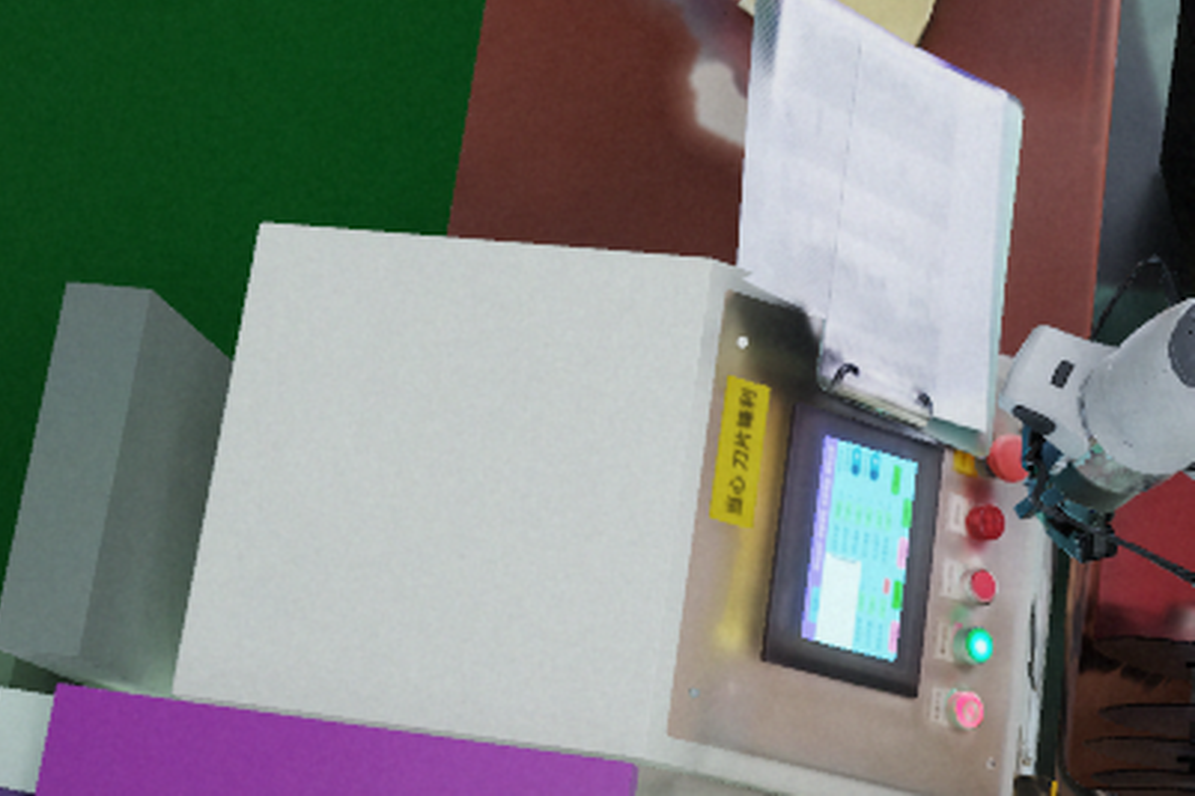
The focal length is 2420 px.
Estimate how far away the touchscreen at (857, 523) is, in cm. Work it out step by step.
Actual size ≈ 20.1 cm
Edges: (838, 679), (870, 423)
Apparent size = √((870 - 838)² + (679 - 423)²) = 258 px
Depth = focal length · actual size / apparent size = 2420 · 20.1 / 258 = 188.5 cm
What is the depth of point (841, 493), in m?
1.863
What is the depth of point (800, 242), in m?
1.900
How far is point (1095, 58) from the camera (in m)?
2.378
